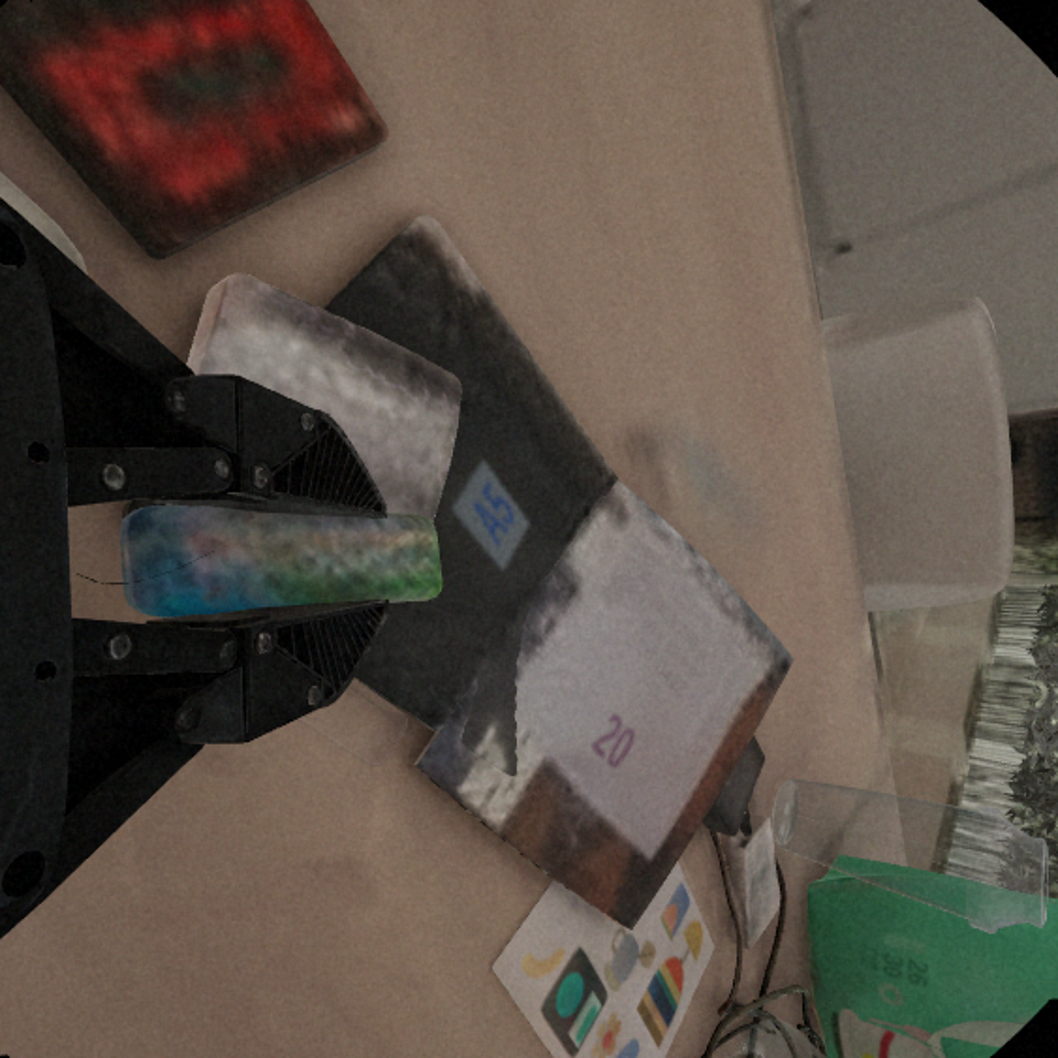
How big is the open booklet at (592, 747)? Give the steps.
Physical size ≈ 22.9 cm
Opposite edges: (518, 852), (717, 572)
Size in pixels = sqrt((717 - 518)^2 + (852 - 572)^2) = 344 px
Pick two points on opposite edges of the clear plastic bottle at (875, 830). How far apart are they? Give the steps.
Physical size ≈ 8.0 cm
Opposite edges: (866, 882), (883, 793)
Size in pixels = sqrt((883 - 866)^2 + (882 - 793)^2) = 91 px
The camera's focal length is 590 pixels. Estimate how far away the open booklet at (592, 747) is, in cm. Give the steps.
Distance from the camera = focal length * physical size / size in pixels = 590 * 22.9 / 344 = 39.3 cm
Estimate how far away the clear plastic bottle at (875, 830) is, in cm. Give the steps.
Distance from the camera = focal length * physical size / size in pixels = 590 * 8.0 / 91 = 51.9 cm
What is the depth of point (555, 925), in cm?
35.8
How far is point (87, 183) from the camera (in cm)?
19.3
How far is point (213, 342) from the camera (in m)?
0.197
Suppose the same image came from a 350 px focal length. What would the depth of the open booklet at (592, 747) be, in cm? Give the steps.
Distance from the camera = focal length * physical size / size in pixels = 350 * 22.9 / 344 = 23.3 cm
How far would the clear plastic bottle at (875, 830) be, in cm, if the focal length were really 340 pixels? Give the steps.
Distance from the camera = focal length * physical size / size in pixels = 340 * 8.0 / 91 = 29.9 cm
